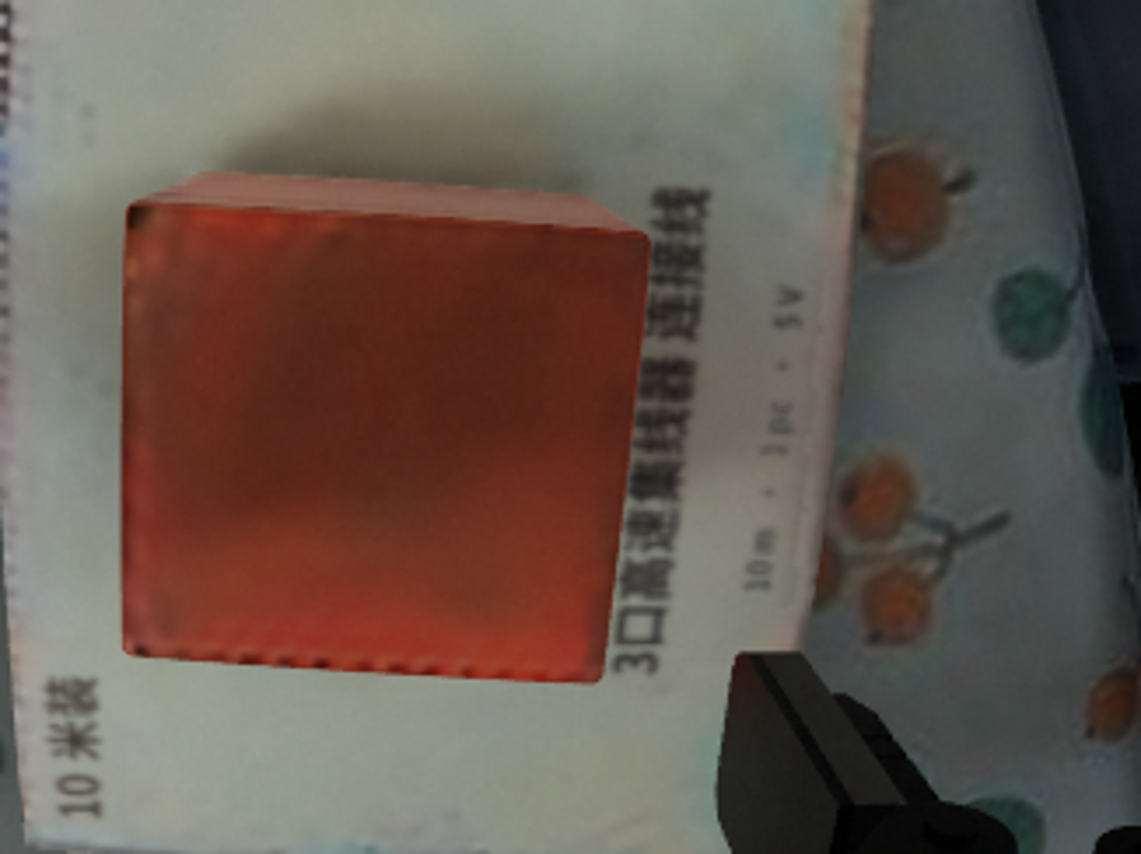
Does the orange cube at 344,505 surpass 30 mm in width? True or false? True.
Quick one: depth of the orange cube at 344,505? 19.2 cm.
